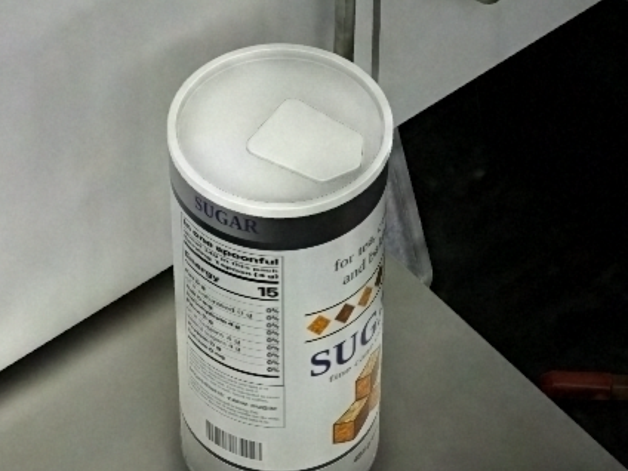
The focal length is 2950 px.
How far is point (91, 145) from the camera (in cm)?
111.1
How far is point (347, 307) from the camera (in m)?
1.04
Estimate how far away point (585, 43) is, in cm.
169.6
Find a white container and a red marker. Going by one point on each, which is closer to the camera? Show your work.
White container: pixel (248, 137), depth ≈ 101.4 cm
Red marker: pixel (584, 381), depth ≈ 170.5 cm
Compare the depths: 101.4 < 170.5
Closer: white container
